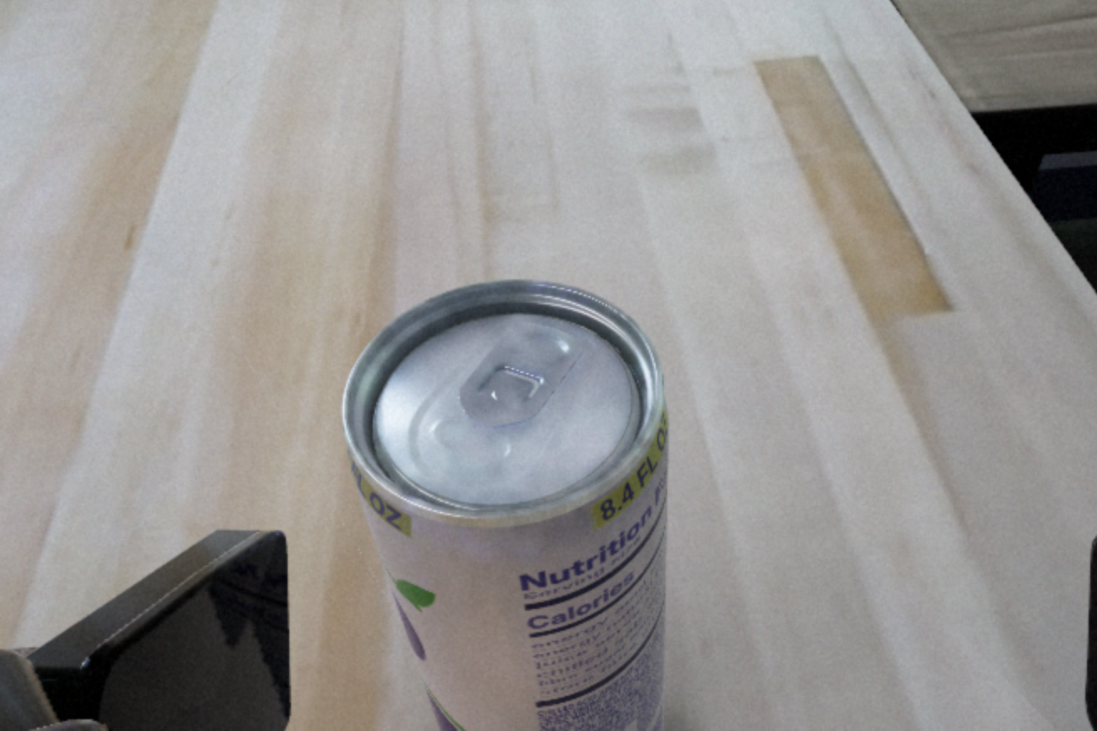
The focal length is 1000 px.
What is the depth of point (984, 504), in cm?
30.6
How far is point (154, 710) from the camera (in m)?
0.077
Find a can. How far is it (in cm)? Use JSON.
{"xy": [455, 489], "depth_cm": 15.1}
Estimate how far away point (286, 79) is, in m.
0.486
